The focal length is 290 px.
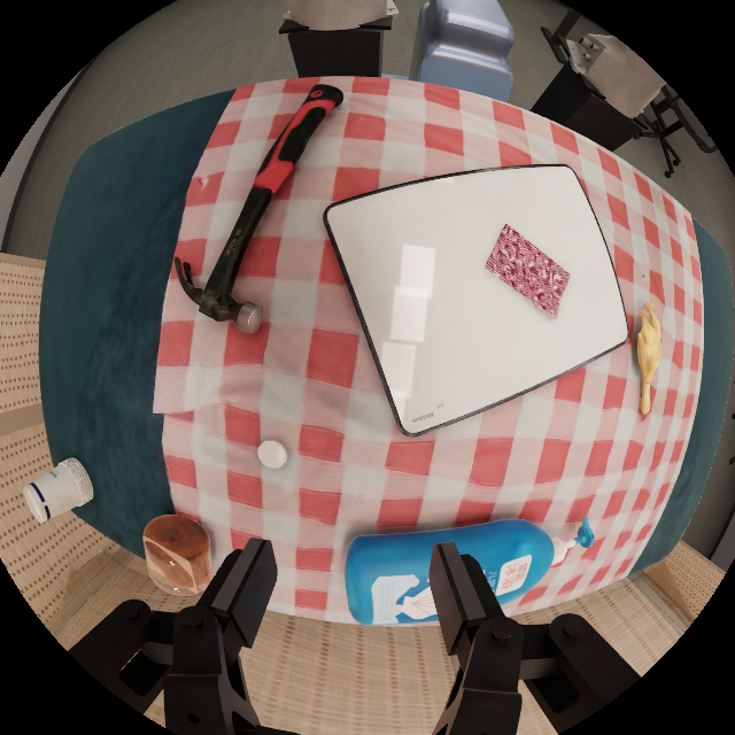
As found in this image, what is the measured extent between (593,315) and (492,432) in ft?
0.57

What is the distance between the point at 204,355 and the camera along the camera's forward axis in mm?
248

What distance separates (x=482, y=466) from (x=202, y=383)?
0.960 ft

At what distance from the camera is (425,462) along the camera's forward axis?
0.848ft

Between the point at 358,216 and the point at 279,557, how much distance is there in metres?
0.37

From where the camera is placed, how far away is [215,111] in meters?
0.22

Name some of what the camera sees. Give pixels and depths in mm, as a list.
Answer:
- transparent round container [198,541]: 236 mm
- white round disc [268,456]: 250 mm
- rectangular card [546,286]: 235 mm
- whiteboard [400,239]: 234 mm

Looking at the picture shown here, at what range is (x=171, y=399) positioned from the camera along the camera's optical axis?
0.829 ft

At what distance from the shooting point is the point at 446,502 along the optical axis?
26.3 cm

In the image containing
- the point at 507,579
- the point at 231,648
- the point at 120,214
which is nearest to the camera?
the point at 231,648

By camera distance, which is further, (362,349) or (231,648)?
(362,349)

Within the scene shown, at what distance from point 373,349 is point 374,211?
0.412ft

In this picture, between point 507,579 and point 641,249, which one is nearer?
point 507,579

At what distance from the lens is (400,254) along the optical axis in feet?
0.77

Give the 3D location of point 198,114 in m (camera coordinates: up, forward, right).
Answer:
(0.328, 0.217, -0.219)

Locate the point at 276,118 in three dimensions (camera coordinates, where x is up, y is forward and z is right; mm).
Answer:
(278, 221, -102)

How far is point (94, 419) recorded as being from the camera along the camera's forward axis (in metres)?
0.26

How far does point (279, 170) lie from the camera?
209mm
